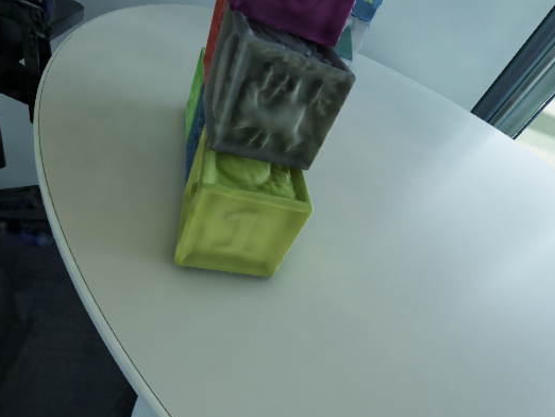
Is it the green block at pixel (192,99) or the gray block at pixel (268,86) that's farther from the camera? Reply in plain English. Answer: Farther: the green block
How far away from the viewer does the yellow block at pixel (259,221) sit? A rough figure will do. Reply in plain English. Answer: Close to 0.16 metres.
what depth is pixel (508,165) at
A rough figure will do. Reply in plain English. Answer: Approximately 0.58 metres.
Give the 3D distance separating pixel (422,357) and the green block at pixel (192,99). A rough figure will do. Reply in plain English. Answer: Best guess: 0.24 metres.
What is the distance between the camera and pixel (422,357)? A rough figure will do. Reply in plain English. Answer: Roughly 0.19 metres from the viewpoint.
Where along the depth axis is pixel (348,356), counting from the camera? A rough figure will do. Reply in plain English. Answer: 0.17 metres.
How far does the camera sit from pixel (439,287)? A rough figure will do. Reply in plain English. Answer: About 0.24 metres from the camera.
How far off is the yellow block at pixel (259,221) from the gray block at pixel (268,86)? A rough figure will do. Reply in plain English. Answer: Best guess: 0.06 metres.
